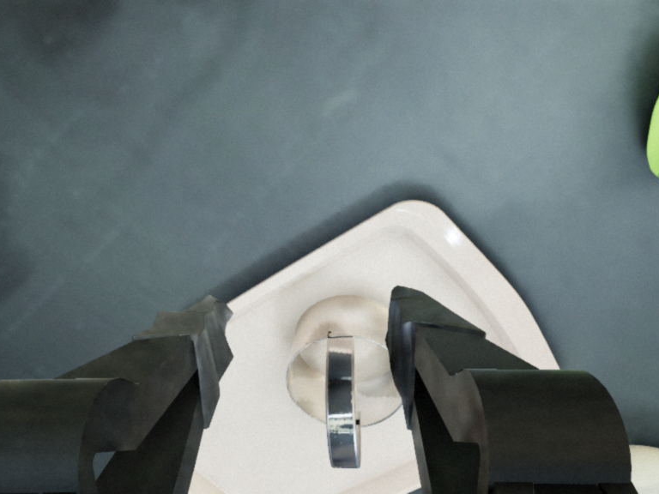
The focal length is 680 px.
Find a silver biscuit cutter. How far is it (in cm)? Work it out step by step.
Location: (318, 394)
Edges: (330, 297), (355, 468)
Size in the image = sqrt((355 - 330)^2 + (468 - 297)^2) = 173 px
Actual size ≈ 8.0 cm
Distance from the camera = focal length * actual size / size in the image = 680 * 8.0 / 173 = 31.4 cm
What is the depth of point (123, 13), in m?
0.272
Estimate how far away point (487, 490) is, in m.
0.092
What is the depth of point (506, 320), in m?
0.316
